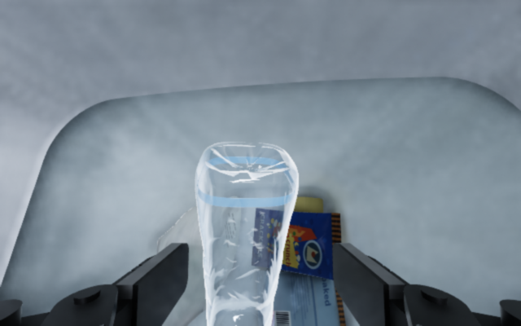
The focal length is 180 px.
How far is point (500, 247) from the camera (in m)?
0.069
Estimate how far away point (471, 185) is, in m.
0.078
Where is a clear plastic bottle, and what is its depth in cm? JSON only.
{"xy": [240, 194], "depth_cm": 8.3}
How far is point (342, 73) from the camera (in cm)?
6.0
